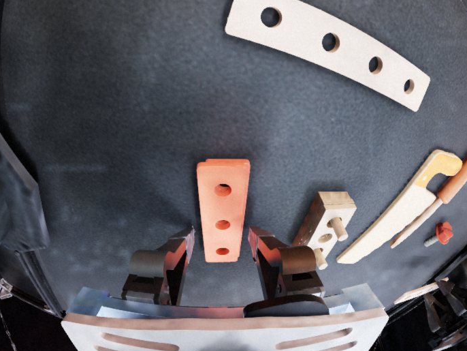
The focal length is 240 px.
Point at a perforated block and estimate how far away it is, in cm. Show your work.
Pixel: (210, 204)
Endpoints: (200, 211), (242, 211)
Apparent span = 242 - 200 = 42 px
Physical span ≈ 3.0 cm
Distance = focal length * physical span / apparent span = 240 * 3.0 / 42 = 17.1 cm
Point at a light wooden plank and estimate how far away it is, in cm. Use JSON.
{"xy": [344, 59], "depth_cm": 11.6}
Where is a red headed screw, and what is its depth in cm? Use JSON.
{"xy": [441, 229], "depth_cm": 20.1}
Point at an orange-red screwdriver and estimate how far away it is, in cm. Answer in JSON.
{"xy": [461, 179], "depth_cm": 15.4}
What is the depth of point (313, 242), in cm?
17.2
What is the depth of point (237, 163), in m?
0.147
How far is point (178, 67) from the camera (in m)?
0.125
